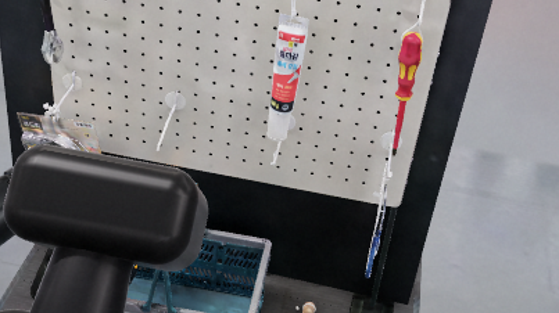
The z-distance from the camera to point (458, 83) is 1.28 metres.
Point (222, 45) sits 1.26 metres from the camera.
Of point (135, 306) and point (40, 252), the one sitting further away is point (40, 252).
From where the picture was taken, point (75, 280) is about 0.63 metres away.
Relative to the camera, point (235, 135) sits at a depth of 1.37 metres.
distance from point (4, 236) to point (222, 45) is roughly 0.42 metres
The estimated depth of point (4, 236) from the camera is 1.11 metres.
